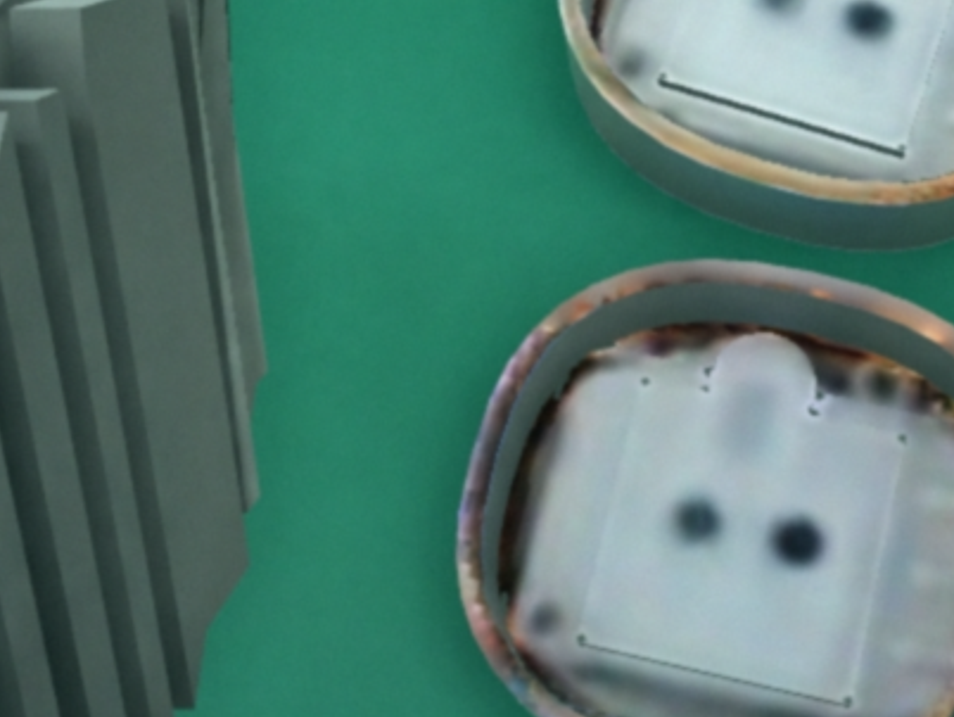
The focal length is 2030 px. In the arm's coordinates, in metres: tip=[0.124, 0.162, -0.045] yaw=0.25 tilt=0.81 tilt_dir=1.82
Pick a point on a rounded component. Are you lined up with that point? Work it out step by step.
Rounded component: at (682, 597)
Going straight down, the gripper lands at: (722, 277)
Gap right in the picture ≈ -0.002 m
Gap up in the picture ≈ -0.016 m
Picture right, in the arm's axes = (cos(yaw), sin(yaw)) = (cos(0.25), sin(0.25)) = (0.969, 0.247)
Picture up, in the arm's axes = (-sin(yaw), cos(yaw)) = (-0.247, 0.969)
Move = gap right * picture right + gap up * picture up = -0.002 * (0.969, 0.247) + (-0.016) * (-0.247, 0.969) = (0.002, -0.016) m
Goal = tip + move = (0.124, 0.162) + (0.002, -0.016) = (0.126, 0.146) m
Distance to move = sqrt(0.002^2 + (-0.016)^2) = 0.016 m
Lined up (within 0.02 m)? 0.016 < 0.02, so yes
